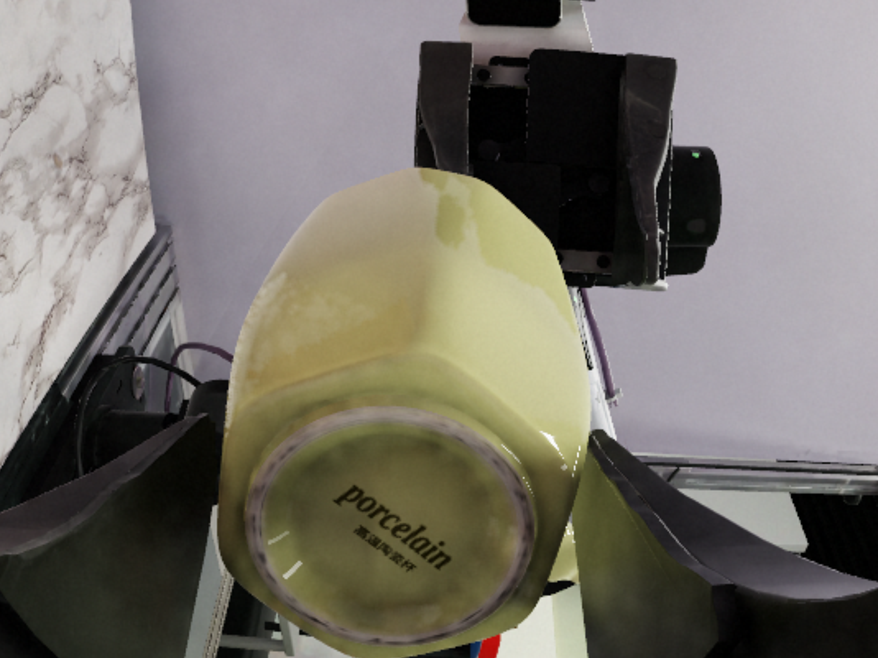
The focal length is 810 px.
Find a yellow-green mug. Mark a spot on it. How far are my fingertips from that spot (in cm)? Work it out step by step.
Where the fingertips would meet: at (394, 415), depth ≈ 14.4 cm
Yellow-green mug: at (464, 329), depth ≈ 12.5 cm
Ahead = object depth − fingertip depth = 12.5 − 14.4 = -1.9 cm
Right of the fingertips ≈ 1.2 cm
Down from the fingertips ≈ -1.3 cm
Total distance = √(ahead² + right² + down²) = √((-1.9)² + 1.2² + (-1.3)²) = 2.6 cm
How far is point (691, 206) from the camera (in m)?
0.388
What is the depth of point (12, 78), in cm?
44.3
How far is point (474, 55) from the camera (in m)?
0.329
